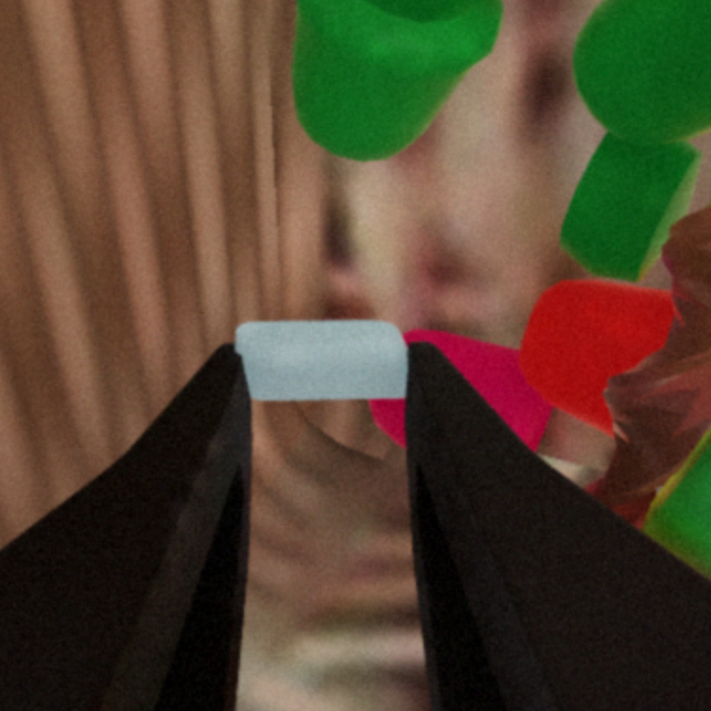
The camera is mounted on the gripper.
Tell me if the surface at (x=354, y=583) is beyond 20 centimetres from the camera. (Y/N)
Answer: N
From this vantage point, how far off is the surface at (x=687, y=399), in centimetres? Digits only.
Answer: 9.7
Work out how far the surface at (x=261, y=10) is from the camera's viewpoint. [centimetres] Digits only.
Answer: 10.9
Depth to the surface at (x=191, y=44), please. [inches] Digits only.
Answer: 3.9
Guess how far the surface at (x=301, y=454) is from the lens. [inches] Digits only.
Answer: 6.0
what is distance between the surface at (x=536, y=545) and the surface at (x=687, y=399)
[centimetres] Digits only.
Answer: 3.6
